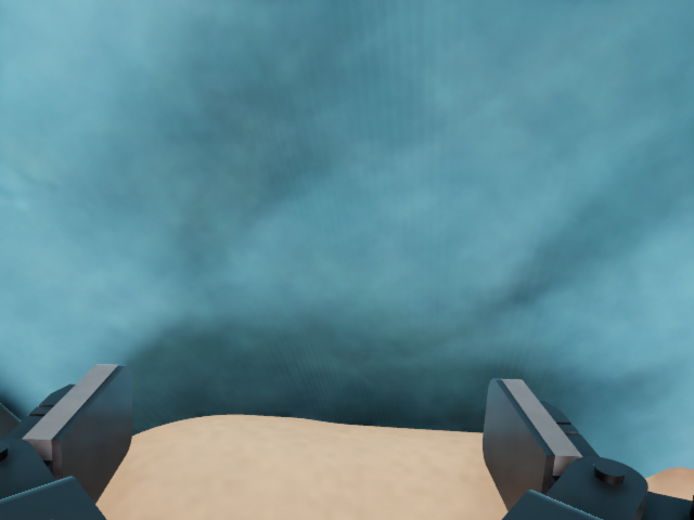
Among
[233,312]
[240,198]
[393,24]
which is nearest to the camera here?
[393,24]

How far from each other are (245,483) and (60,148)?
9.3 cm

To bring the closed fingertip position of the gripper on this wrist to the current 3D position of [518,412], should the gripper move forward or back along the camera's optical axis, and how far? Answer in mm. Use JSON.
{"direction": "back", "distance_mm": 26}

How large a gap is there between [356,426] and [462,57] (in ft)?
0.386

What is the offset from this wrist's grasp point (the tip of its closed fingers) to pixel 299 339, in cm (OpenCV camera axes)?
(-0.6, -1.0, 3.4)

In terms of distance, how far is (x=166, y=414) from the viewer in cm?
20.3

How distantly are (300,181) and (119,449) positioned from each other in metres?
0.076

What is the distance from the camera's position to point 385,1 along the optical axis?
0.405 ft

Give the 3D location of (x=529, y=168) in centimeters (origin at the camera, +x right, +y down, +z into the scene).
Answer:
(4.6, -2.3, 14.7)

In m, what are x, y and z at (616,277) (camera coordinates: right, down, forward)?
(0.077, 0.005, 0.168)

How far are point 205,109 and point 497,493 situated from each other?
0.399 ft

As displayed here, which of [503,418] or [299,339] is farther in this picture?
[299,339]

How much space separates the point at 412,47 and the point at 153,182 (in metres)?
0.072

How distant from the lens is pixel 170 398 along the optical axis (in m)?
0.198

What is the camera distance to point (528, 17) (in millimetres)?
125

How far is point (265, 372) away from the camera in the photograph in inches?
7.52

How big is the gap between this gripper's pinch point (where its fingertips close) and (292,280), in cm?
3.6

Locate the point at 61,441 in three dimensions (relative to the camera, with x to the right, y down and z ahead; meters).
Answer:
(-0.050, 0.032, 0.102)

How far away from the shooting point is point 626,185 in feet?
0.493

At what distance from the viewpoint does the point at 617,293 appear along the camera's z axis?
0.563 ft

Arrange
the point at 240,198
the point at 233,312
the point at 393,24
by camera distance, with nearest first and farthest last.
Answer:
the point at 393,24, the point at 240,198, the point at 233,312

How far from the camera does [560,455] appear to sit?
4.15 inches

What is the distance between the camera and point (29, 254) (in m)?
0.162

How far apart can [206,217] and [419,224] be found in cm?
5.6

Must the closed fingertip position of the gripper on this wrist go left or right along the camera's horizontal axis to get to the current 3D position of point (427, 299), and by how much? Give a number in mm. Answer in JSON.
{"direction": "right", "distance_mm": 33}

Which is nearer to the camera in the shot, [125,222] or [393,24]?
[393,24]

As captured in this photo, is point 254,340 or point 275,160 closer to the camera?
point 275,160
